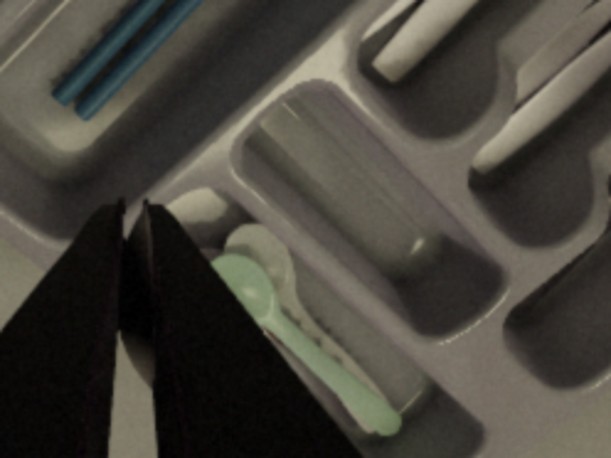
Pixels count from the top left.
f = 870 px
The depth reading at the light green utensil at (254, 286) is 14.1 in.
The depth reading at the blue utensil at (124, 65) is 12.1 in.
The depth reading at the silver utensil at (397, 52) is 13.6 in.
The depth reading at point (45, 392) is 3.7 in.
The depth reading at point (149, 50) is 12.1 in.
